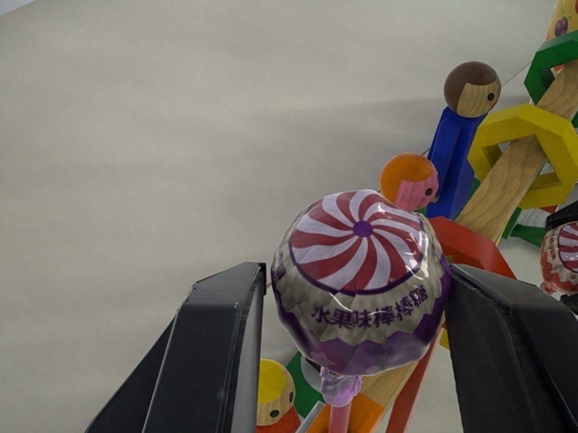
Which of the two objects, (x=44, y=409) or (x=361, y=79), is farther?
(x=361, y=79)

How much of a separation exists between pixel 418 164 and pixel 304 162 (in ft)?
0.636

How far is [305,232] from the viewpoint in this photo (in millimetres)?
89

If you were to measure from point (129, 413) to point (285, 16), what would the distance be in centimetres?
62.7

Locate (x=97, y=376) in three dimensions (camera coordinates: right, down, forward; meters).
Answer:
(-0.115, 0.097, 0.387)

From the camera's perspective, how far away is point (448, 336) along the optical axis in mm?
98

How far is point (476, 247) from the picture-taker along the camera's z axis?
0.170 meters

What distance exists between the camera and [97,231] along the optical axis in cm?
46.1

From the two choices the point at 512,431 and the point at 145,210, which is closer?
the point at 512,431

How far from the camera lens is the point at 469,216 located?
19.1 cm

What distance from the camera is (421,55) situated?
2.004 feet

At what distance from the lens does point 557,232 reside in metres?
0.232

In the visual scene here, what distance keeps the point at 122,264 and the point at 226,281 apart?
1.223ft

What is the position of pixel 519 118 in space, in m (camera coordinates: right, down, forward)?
(0.074, -0.032, 0.206)

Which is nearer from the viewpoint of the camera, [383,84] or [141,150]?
[141,150]

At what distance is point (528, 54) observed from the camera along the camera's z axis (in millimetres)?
615

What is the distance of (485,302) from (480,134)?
5.88 inches
